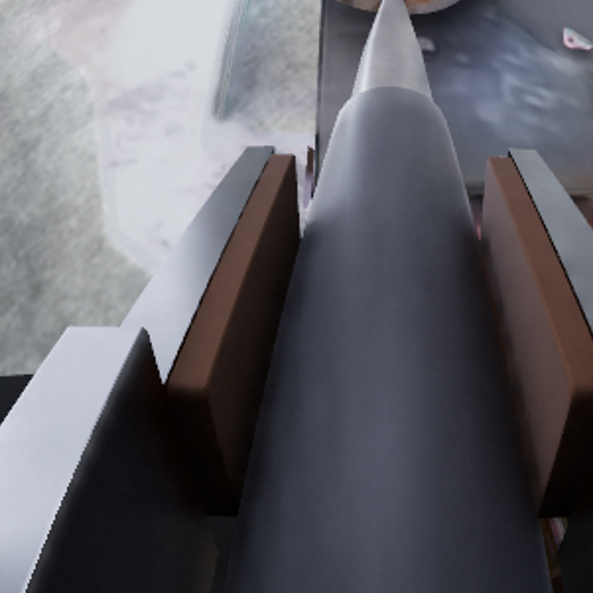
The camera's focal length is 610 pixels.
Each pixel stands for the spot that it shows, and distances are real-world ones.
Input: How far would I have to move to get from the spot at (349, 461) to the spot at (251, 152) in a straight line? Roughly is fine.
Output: approx. 0.05 m
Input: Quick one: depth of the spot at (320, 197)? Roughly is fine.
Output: approx. 0.09 m
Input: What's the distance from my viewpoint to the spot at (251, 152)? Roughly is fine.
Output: approx. 0.08 m
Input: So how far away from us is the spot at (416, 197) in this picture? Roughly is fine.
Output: approx. 0.08 m
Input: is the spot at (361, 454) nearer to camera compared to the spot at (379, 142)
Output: yes
